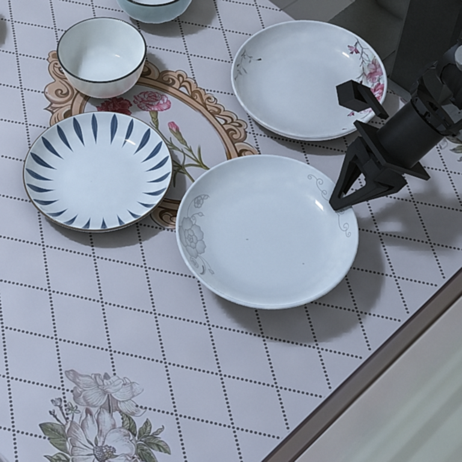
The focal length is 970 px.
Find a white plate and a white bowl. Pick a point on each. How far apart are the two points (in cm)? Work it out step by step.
White plate: at (272, 232), depth ≈ 114.7 cm
White bowl: at (92, 61), depth ≈ 132.4 cm
Gap across the image ≈ 33.2 cm
Depth gap = 132.4 - 114.7 = 17.7 cm
Total distance = sqrt(gap across the image^2 + depth gap^2) = sqrt(33.2^2 + 17.7^2) = 37.6 cm
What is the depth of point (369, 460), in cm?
104.0
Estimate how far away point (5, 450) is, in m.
1.032
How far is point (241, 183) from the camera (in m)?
1.175
